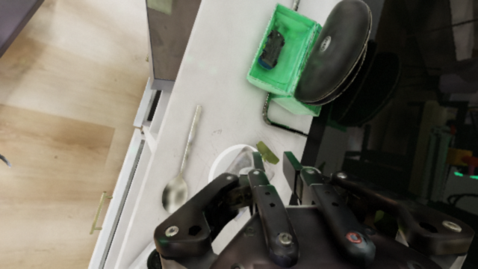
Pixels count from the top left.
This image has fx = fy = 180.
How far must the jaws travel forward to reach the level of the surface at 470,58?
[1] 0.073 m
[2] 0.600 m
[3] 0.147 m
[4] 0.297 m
1
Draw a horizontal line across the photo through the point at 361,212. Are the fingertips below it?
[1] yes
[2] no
2
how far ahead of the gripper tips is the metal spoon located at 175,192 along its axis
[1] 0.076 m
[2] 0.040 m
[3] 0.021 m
1
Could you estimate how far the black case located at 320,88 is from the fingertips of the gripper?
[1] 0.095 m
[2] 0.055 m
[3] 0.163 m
3
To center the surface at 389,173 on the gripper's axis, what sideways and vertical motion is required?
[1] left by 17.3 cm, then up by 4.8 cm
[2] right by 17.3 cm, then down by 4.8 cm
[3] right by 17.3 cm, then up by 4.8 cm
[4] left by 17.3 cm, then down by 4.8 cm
2
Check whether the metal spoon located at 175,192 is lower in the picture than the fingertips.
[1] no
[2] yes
2
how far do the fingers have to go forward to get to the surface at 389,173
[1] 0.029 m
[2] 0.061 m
2
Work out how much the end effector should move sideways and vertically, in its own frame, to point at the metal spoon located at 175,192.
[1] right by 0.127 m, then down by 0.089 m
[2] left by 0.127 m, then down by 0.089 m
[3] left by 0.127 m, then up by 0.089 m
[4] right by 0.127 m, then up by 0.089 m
2
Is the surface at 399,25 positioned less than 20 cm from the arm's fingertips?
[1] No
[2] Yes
1
